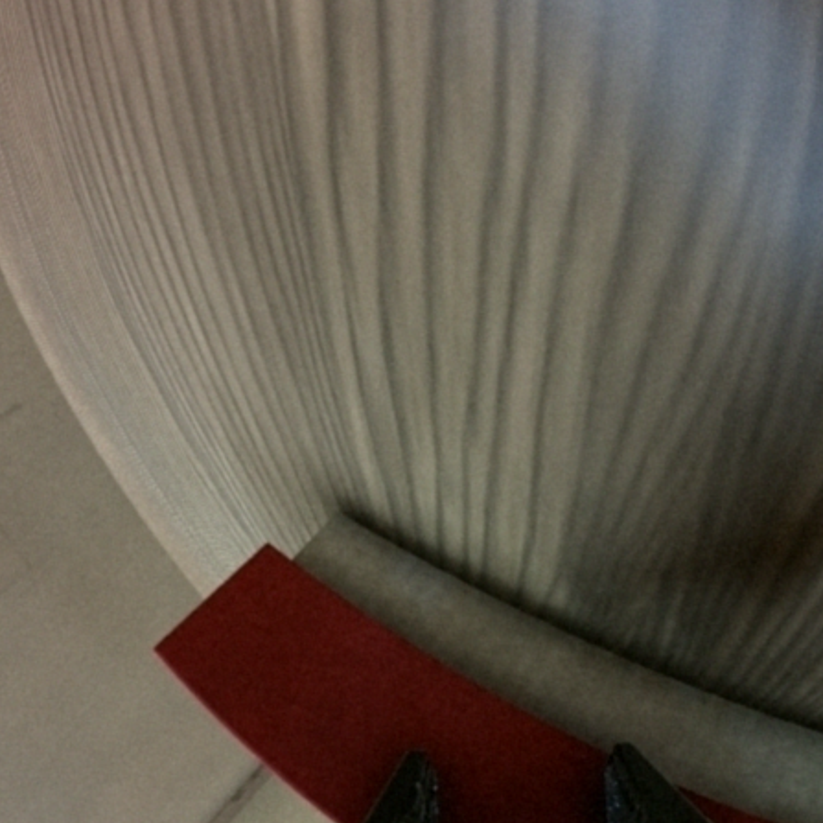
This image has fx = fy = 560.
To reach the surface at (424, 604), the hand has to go left.
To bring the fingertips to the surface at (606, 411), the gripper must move 1.1 cm right, 6.7 cm up and 0.9 cm forward.
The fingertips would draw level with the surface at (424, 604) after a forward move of 4.8 cm.
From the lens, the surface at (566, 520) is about 9.9 cm away.
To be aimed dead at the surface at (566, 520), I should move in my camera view up.
